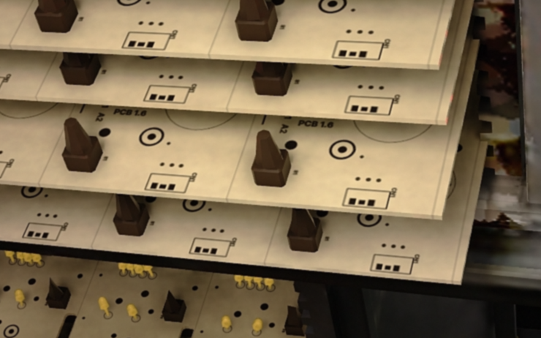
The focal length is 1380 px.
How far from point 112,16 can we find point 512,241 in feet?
0.52

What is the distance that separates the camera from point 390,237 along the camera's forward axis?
0.39m

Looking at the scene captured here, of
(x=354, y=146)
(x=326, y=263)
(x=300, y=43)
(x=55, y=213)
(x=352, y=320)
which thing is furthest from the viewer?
(x=352, y=320)

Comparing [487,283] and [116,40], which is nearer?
[116,40]

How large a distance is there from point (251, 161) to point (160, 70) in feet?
0.11

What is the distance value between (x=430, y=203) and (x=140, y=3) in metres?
0.09

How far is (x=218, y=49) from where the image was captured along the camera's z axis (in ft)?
1.08

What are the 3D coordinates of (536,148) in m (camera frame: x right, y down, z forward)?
(0.076, -0.006, 0.393)

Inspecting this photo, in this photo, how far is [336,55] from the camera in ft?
1.05

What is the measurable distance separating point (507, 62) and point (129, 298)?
0.25m

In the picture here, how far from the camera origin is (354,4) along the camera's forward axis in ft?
1.09

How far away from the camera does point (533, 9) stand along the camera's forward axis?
35.5 centimetres

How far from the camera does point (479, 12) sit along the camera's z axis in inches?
14.46

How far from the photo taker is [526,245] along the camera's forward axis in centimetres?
43.1

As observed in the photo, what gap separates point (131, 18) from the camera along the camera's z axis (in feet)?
1.12

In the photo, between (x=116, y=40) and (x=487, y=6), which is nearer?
(x=116, y=40)

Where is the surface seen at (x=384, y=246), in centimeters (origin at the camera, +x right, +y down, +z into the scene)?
(3.2, 2.1, 38.3)

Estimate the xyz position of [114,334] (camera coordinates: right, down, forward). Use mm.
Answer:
(-65, 69, 572)

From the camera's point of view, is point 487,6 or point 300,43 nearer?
point 300,43

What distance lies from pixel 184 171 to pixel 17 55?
57 mm

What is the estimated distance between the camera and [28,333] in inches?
22.83

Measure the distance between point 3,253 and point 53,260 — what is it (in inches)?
0.99

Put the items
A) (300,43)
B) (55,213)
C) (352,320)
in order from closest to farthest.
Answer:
(300,43)
(55,213)
(352,320)
